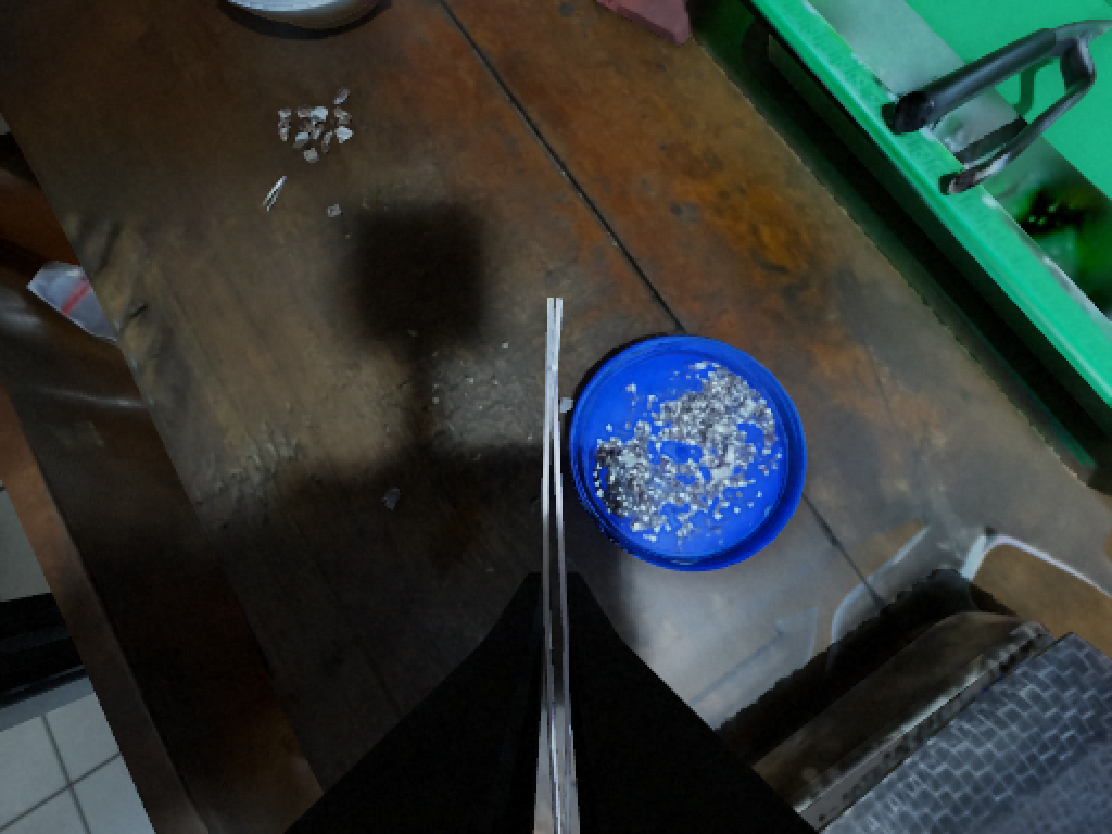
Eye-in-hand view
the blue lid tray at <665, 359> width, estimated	8.4 cm
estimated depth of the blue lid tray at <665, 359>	17.7 cm
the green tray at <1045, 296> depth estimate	14.2 cm
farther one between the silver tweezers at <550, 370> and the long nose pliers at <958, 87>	the long nose pliers
